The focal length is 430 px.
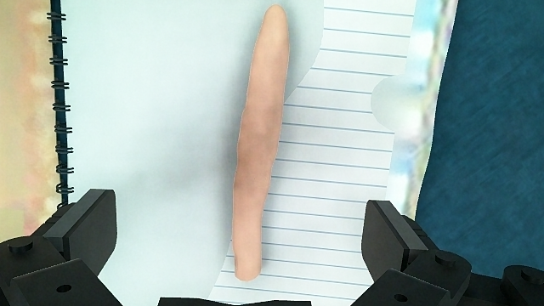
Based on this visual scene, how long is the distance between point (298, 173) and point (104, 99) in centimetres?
8.3

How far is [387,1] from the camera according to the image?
163 millimetres

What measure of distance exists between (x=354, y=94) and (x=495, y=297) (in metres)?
0.094

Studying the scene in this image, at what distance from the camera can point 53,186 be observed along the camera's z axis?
18.3 centimetres

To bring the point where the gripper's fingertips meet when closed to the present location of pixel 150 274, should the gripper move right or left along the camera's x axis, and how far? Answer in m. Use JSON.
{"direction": "left", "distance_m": 0.043}

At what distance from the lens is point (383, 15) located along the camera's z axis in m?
0.165

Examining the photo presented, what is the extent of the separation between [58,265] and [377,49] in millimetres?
134

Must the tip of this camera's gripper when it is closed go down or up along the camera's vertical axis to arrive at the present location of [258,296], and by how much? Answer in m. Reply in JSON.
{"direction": "down", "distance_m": 0.043}

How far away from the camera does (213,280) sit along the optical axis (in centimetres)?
19.2

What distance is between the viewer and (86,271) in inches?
3.26

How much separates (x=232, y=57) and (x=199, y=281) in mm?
99

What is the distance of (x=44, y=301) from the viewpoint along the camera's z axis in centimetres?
7.3

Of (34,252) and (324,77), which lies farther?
(324,77)

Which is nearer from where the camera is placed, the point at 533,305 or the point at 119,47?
the point at 533,305

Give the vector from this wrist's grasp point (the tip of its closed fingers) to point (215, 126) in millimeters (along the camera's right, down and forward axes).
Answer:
(-12, -33, 20)

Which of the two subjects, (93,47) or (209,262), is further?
(209,262)

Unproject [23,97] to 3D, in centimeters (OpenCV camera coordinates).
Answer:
(-10.0, -2.2, 17.3)

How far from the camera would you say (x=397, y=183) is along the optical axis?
18.3 centimetres

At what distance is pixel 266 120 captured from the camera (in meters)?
0.158

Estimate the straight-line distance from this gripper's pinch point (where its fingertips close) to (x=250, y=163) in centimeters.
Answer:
2.0

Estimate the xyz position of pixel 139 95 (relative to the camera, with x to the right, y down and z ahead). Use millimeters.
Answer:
(-52, -23, 169)

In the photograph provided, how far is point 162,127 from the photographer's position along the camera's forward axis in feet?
0.568

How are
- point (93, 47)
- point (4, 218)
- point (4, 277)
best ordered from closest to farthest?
point (4, 277) → point (93, 47) → point (4, 218)

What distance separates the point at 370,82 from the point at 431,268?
0.293 feet

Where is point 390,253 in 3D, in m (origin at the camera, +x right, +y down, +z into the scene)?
(0.034, 0.029, 0.122)

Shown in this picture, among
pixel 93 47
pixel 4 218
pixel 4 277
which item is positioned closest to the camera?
pixel 4 277

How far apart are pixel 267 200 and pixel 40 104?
0.100 meters
